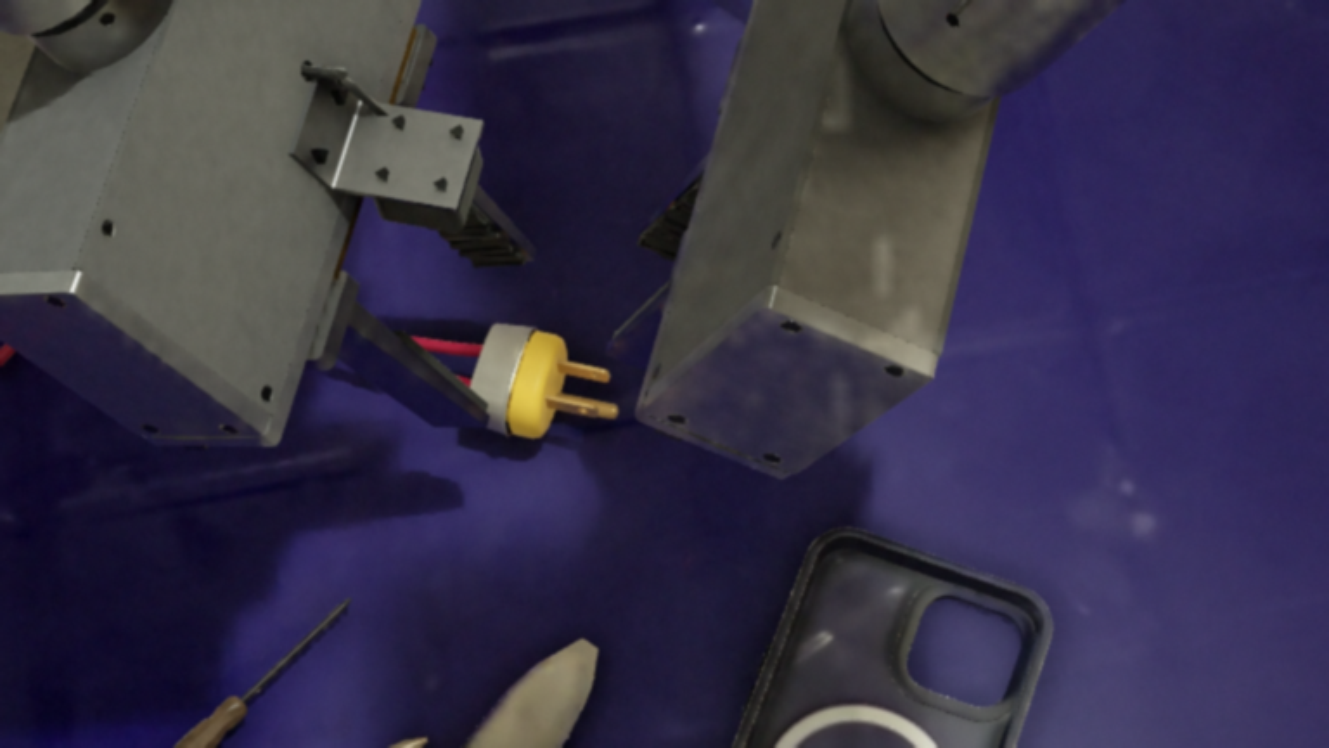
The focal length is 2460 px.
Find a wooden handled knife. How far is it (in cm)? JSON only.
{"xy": [571, 670], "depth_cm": 73.3}
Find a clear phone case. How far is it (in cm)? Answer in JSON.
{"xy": [853, 703], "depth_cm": 73.4}
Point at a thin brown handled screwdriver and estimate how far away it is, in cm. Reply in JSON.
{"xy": [222, 722], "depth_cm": 72.4}
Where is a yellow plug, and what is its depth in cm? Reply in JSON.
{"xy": [549, 352], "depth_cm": 75.7}
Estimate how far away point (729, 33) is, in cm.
84.1
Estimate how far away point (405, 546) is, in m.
0.76
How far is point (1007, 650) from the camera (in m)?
0.75
